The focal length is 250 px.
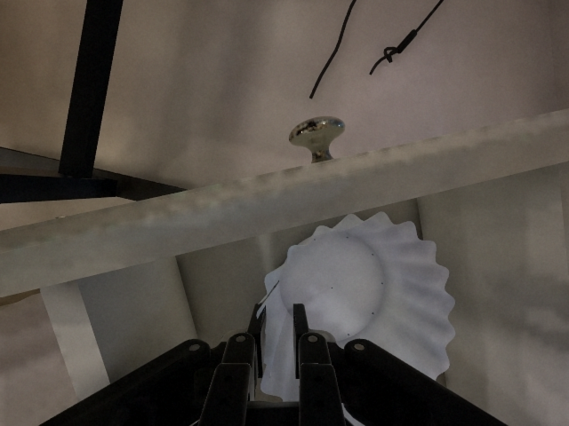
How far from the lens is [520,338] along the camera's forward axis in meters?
0.144

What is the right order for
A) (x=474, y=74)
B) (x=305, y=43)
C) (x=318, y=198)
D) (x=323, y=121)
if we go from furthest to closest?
(x=474, y=74) > (x=305, y=43) > (x=323, y=121) > (x=318, y=198)

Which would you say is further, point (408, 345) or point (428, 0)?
point (428, 0)

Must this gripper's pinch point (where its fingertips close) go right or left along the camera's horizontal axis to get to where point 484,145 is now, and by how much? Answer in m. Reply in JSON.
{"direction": "right", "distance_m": 0.062}

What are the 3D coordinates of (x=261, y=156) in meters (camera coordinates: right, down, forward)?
(-0.081, -0.202, 0.906)

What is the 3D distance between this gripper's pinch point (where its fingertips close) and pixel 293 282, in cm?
3.9

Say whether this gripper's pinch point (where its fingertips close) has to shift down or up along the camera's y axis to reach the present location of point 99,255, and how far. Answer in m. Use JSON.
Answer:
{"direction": "up", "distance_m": 0.054}

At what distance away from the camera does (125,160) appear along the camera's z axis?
0.850 meters

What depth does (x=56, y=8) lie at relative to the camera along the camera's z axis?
78.7cm

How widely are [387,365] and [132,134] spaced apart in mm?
983

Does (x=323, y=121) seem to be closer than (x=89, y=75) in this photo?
Yes

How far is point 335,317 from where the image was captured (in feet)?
0.669

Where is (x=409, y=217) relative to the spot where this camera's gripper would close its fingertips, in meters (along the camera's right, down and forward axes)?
(0.106, -0.061, 0.053)

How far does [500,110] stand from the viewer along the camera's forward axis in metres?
1.008

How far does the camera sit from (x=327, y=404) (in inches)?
2.74

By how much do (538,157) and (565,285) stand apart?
0.268 feet

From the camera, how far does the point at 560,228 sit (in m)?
0.112

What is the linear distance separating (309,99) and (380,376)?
0.945 meters

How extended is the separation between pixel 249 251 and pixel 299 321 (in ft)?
0.253

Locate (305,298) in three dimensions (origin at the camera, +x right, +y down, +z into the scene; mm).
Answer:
(16, 66, 195)

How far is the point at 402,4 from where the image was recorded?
0.922 metres

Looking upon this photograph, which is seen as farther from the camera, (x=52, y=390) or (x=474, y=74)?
(x=474, y=74)

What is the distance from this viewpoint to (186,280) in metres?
0.189

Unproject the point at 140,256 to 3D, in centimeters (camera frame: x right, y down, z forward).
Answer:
(-3.7, 1.1, 6.5)

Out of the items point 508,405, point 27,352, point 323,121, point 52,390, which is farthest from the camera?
point 27,352

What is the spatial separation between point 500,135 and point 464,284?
0.138 metres

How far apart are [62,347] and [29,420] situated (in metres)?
0.268
